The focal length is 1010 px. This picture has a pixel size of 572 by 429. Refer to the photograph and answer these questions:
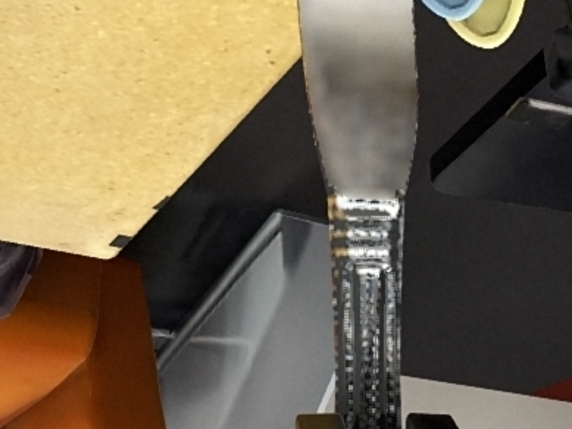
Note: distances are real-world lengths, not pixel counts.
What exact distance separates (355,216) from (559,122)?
0.27 meters

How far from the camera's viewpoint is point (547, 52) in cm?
41.8

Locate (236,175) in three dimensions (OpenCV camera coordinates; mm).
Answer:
(-104, -81, 2082)

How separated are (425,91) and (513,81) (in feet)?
4.39

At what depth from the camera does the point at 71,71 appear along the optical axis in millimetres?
463

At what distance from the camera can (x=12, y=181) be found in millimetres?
559

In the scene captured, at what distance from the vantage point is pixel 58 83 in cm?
47.2

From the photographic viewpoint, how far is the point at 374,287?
172 millimetres

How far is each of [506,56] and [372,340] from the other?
162.5cm

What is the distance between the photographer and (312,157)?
6.640ft

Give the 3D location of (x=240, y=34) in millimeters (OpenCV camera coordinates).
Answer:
(-20, -79, 443)

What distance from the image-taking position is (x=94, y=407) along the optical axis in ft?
5.98

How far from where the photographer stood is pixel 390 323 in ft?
0.56

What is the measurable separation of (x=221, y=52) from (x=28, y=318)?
1400 mm

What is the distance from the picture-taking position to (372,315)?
0.560ft

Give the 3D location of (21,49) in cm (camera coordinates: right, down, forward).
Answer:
(-11.9, -7.5, 44.6)
